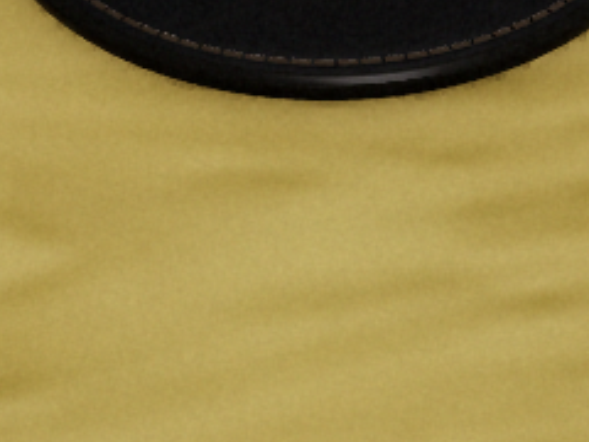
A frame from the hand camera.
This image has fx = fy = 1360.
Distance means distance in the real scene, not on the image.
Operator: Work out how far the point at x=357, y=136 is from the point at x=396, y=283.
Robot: 26 millimeters
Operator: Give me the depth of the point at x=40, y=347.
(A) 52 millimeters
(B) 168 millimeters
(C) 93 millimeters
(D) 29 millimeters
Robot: (B)
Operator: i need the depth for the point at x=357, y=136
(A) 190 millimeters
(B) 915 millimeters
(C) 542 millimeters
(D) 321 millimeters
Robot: (A)
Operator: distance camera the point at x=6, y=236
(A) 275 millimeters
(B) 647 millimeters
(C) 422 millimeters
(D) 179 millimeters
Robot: (D)
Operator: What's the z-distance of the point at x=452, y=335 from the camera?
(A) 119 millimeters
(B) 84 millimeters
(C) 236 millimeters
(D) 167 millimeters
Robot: (D)
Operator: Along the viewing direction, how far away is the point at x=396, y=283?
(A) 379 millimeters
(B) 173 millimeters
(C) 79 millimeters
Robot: (B)
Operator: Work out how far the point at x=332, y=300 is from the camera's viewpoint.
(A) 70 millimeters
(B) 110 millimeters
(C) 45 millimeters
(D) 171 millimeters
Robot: (D)
